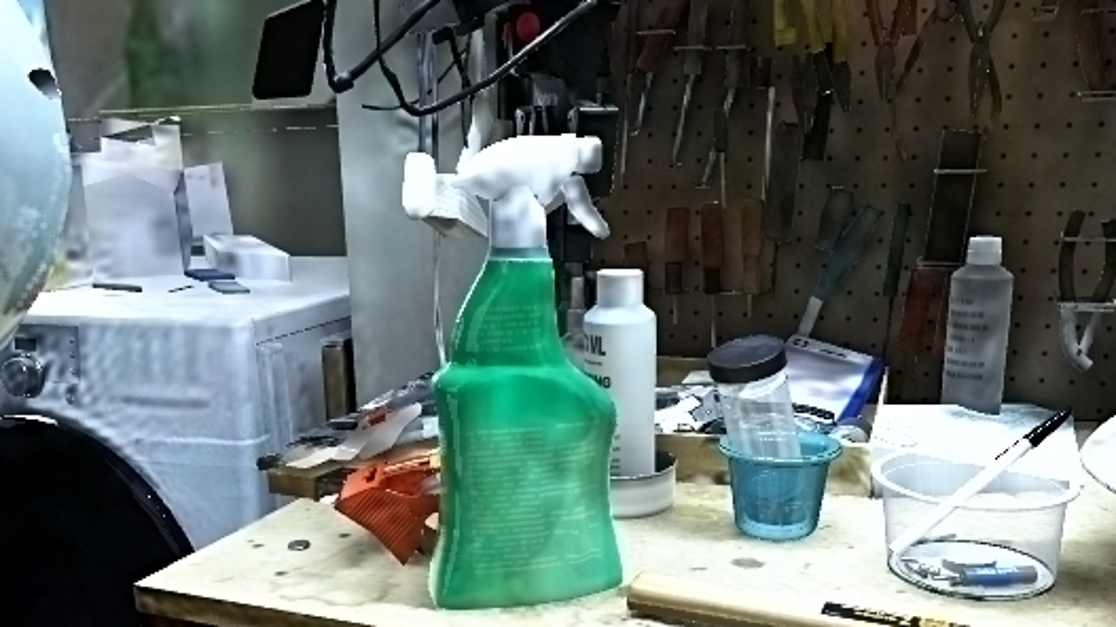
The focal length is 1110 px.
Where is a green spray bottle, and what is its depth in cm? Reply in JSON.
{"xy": [553, 511], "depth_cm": 64.3}
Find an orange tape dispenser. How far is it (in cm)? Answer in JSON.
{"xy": [378, 505], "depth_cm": 70.9}
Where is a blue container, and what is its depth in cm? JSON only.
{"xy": [774, 488], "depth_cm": 72.9}
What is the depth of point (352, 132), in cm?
127.1
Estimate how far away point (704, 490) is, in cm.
85.8
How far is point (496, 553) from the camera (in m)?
0.642
